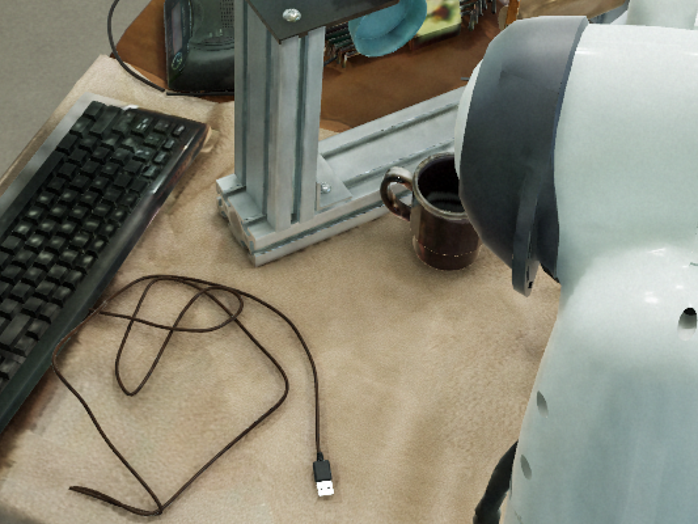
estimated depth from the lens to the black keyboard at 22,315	4.1 ft
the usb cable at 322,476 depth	3.9 ft
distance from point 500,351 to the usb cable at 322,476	0.7 ft
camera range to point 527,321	4.3 ft
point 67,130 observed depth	4.6 ft
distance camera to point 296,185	4.2 ft
